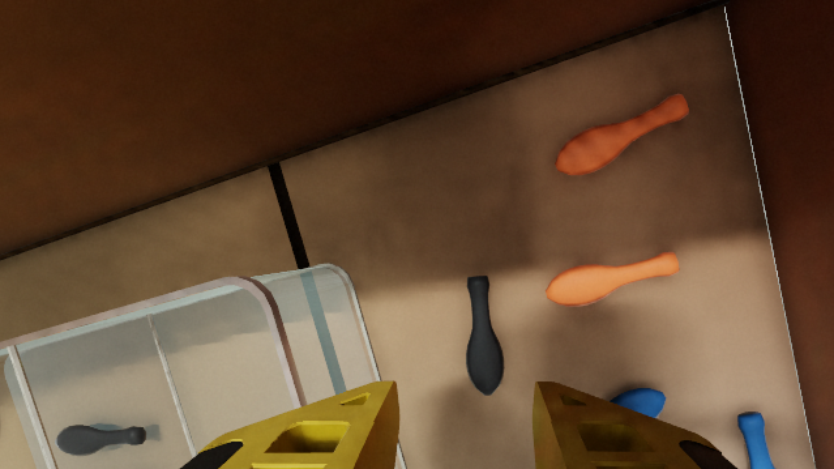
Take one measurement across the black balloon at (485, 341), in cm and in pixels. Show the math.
Real size ≈ 4.8 cm
Opposite edges: (485, 275), (485, 395)
Size in the image = 395 − 275 = 120 px
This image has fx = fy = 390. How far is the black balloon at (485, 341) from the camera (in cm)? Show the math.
Depth = focal length × real size / size in the image = 390 × 4.8 / 120 = 15.6 cm
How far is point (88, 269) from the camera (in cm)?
18.5
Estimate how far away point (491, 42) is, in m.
0.120
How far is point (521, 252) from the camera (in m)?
0.154
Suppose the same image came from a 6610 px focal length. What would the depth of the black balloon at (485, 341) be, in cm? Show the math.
Depth = focal length × real size / size in the image = 6610 × 4.8 / 120 = 264.4 cm
